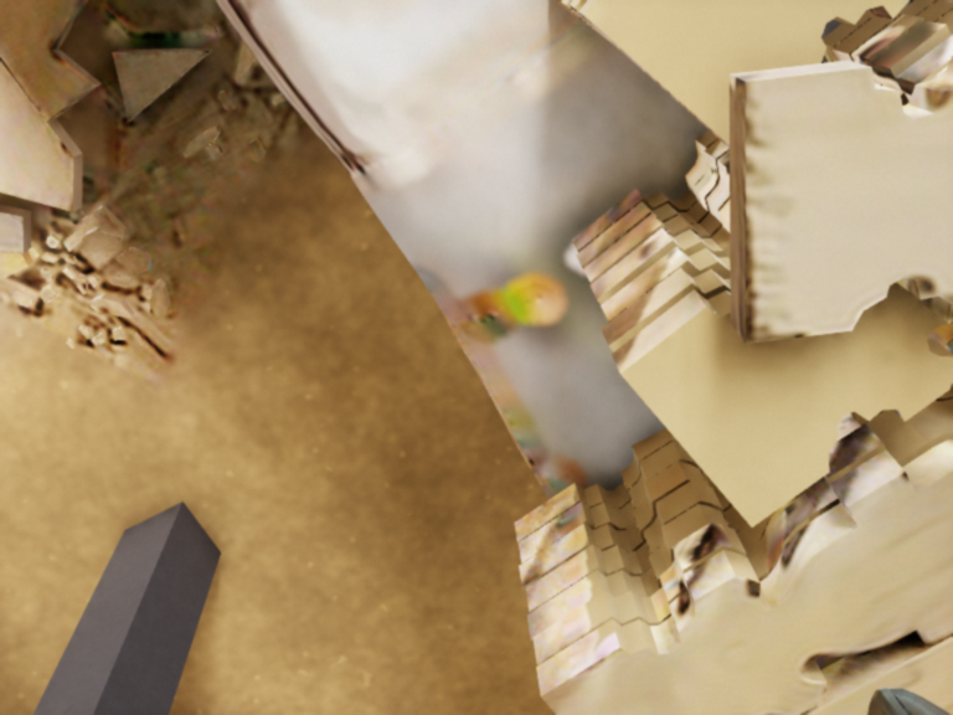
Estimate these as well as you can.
From the fingertips, how far forward (along the gripper axis) is the brown stepped block at pixel (664, 212), in centimeters? Return JSON. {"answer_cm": 24.6}
State the lateral offset of the brown stepped block at pixel (664, 212) with respect to the gripper tips. Measure in centimeters. Return JSON. Positive means right. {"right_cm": 7.8}
Suppose you drive the end effector forward by 27 centimeters. Would you still come up short of the stepped block at pixel (675, 261)? Return JSON. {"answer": false}
Which way should the end effector shift to line up with the stepped block at pixel (675, 261), left or right? Return JSON. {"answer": "right"}
How far is the spot at (853, 680) from where the fingertips are, in centimeters? Return JSON. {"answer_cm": 26.5}
I need to know which of the spot at (777, 479) and the spot at (549, 507) is closer to the gripper fingertips. Return JSON. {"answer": "spot at (777, 479)"}
